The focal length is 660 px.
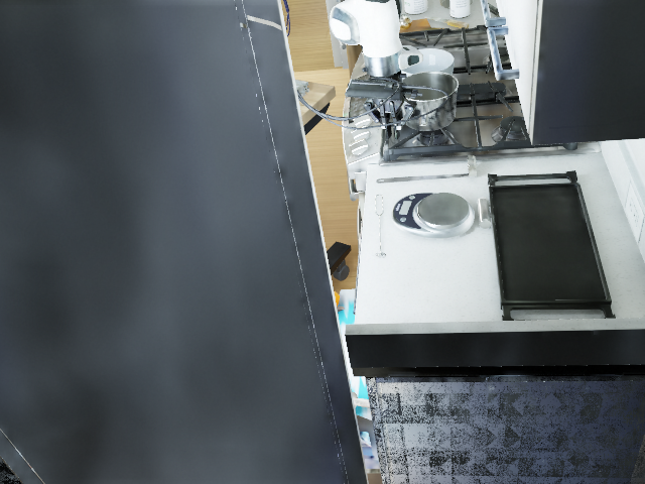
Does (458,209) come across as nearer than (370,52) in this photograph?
No

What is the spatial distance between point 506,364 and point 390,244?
0.438m

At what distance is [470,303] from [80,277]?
2.597ft

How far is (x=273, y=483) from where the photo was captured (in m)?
1.677

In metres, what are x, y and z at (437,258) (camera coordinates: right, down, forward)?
(0.269, 0.039, 1.528)

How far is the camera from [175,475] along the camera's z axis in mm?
1699

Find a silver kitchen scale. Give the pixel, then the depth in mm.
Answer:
(442,206), 1613 mm

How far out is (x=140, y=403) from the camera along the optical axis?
4.909ft

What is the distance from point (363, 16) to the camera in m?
1.414

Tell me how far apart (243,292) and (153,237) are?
0.630ft

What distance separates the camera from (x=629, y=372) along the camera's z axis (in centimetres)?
126.1

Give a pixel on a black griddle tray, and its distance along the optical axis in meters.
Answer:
(547, 264), 1.428 meters

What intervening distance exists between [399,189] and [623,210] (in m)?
0.551

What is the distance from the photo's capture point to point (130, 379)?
1.438m

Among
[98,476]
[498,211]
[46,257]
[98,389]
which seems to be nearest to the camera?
[46,257]

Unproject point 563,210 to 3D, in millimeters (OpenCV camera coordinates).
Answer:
(573, -75, 1554)

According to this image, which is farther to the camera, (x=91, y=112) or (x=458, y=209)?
(x=458, y=209)

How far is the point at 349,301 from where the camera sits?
2.204 metres

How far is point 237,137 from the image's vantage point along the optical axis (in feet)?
3.259
